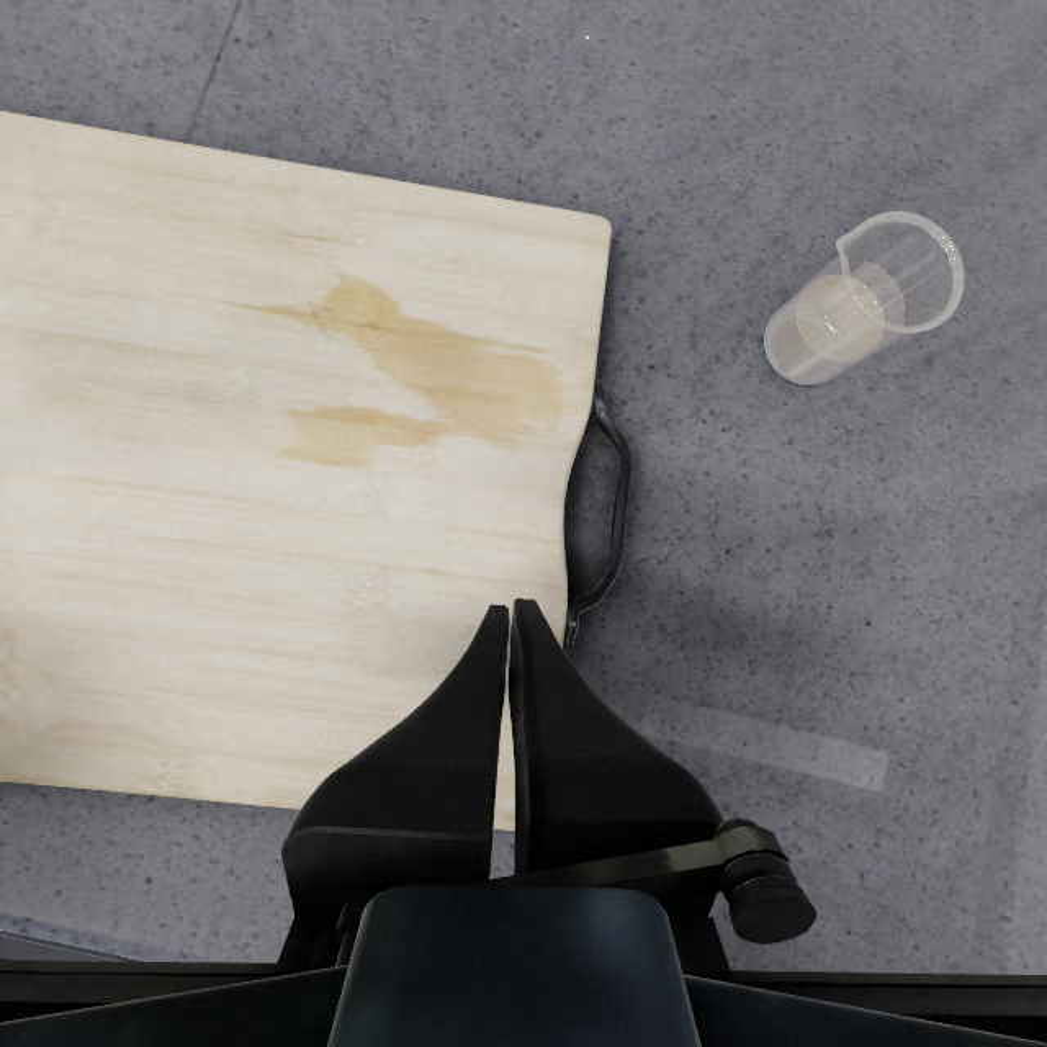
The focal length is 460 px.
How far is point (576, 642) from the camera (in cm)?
21.2
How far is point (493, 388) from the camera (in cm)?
20.3
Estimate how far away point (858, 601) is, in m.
0.223
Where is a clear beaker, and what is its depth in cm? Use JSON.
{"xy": [916, 272], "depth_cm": 18.9}
